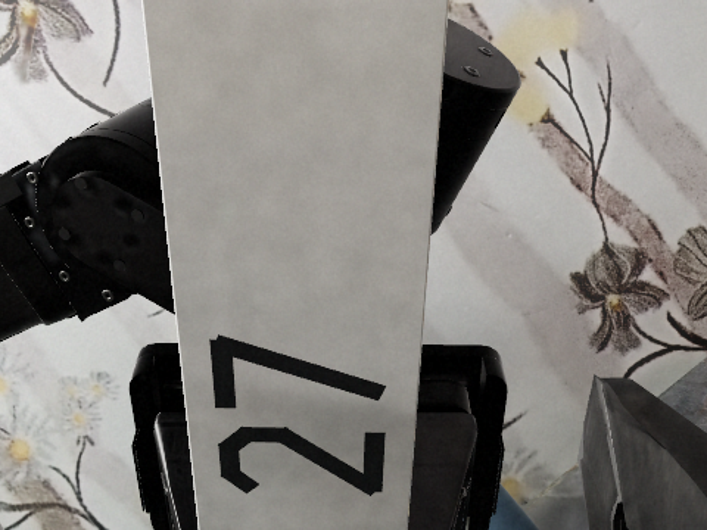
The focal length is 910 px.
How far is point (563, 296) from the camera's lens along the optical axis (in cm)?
85.4

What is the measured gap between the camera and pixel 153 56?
0.339ft

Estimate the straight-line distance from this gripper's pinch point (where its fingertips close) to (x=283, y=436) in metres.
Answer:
0.031

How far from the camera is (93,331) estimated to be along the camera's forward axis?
2.646 feet

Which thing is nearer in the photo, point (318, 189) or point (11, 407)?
point (318, 189)

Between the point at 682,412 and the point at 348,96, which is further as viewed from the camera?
the point at 682,412

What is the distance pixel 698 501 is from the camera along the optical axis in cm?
7.4

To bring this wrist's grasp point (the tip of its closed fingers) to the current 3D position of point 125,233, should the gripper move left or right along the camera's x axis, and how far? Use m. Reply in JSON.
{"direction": "left", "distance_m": 0.063}

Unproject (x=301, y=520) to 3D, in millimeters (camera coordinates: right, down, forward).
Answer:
(-8, 41, 146)

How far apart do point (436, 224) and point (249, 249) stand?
0.638 feet

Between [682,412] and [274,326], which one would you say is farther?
[682,412]

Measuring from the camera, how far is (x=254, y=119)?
0.108 m

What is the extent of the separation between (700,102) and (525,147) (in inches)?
6.67

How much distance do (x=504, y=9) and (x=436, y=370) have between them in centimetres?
63.6

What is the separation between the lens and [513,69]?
0.297 meters

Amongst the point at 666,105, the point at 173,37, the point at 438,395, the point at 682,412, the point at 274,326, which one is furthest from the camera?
the point at 666,105

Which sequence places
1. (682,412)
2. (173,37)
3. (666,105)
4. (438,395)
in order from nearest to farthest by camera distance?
(173,37) → (438,395) → (682,412) → (666,105)

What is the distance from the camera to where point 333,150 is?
0.110m

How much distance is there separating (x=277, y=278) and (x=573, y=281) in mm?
764

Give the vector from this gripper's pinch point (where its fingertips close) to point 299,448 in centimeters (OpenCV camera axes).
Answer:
(0.6, 0.7, 3.1)

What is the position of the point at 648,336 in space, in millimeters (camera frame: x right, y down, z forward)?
(278, 67, 865)

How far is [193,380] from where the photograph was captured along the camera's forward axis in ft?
0.425

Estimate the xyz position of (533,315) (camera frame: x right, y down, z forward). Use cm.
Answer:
(16.8, 4.7, 85.2)

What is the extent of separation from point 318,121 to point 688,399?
0.744 m

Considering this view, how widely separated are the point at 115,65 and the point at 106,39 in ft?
0.078

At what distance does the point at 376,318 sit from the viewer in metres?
0.124

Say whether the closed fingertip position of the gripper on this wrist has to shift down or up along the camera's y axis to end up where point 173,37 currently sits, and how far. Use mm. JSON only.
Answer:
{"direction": "up", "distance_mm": 46}
